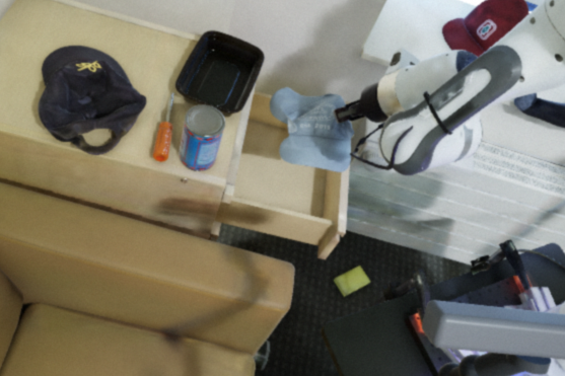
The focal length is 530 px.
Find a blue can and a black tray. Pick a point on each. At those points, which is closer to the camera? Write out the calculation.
Blue can: pixel (199, 142), depth ≈ 97.1 cm
Black tray: pixel (217, 85), depth ≈ 117.8 cm
Depths: 97.1 < 117.8
Closer: blue can
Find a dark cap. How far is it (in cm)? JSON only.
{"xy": [86, 73], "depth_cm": 103.1}
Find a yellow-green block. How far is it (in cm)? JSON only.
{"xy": [349, 281], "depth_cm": 181.7}
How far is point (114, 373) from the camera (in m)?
1.068
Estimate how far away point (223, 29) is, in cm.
134.0
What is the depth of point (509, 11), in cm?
137.7
